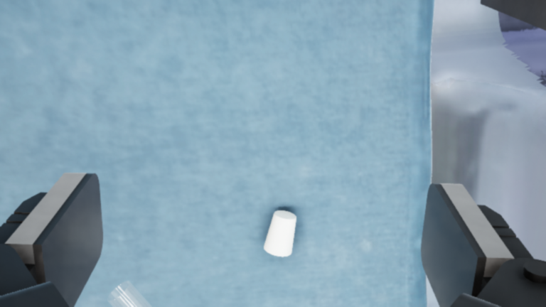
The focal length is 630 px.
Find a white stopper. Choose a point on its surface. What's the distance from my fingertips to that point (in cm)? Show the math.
Where the fingertips would meet: at (263, 208), depth ~ 15.4 cm
White stopper: at (284, 228), depth ~ 42.2 cm
Forward = object depth - fingertip depth = 42.2 - 15.4 = 26.8 cm
Right of the fingertips ~ 1.0 cm
Down from the fingertips ~ 3.7 cm
Total distance = sqrt(forward**2 + right**2 + down**2) = sqrt(26.8**2 + 1.0**2 + 3.7**2) = 27.1 cm
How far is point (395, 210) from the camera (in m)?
0.438
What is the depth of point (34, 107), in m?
0.405
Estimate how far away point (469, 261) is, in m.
0.117
